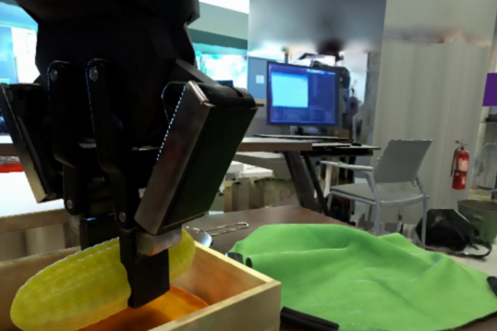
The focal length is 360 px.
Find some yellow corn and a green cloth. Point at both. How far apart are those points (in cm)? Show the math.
Yellow corn: pixel (103, 290), depth: about 14.9 cm
Green cloth: pixel (327, 284), depth: about 37.4 cm
Difference in the image plane: about 13.6 cm
Depth difference = 37.4 - 14.9 = 22.5 cm
Straight-line distance = sqrt(difference in the image plane^2 + depth difference^2) = sqrt(13.6^2 + 22.5^2) = 26.3 cm
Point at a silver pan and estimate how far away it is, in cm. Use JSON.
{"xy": [197, 237], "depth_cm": 45.6}
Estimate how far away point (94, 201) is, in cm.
17.0
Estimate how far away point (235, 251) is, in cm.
43.4
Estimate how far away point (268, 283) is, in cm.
17.9
